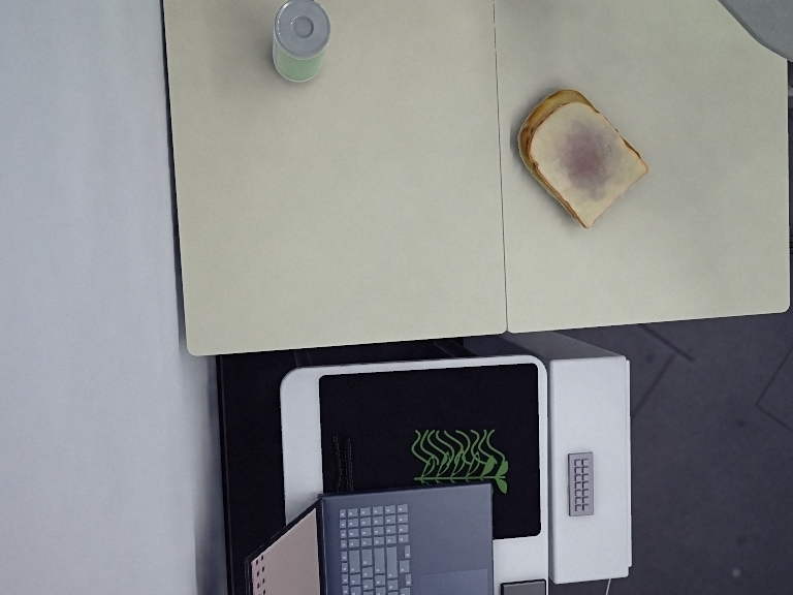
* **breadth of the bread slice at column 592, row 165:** 0.14 m.
